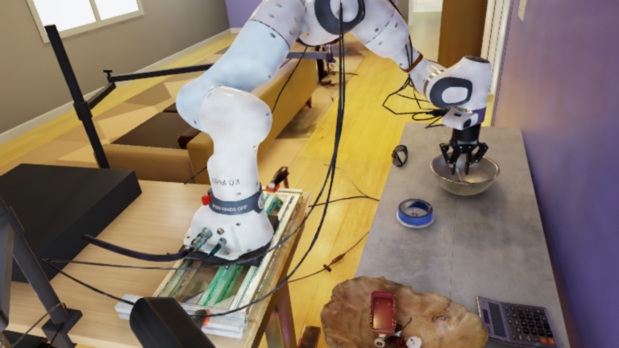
| nearest to cam (the red toy wagon at pixel (381,304)|the black sunglasses at pixel (402,147)) | red toy wagon |
| range to the blue tape at pixel (417,204) (millimetres) | 1170 |
| camera proximity the spot at pixel (57,53) vs the spot at pixel (531,42) | spot at pixel (57,53) |
| nearer to lens (the spot at pixel (309,274) / the spot at pixel (35,239)) | spot at pixel (35,239) |
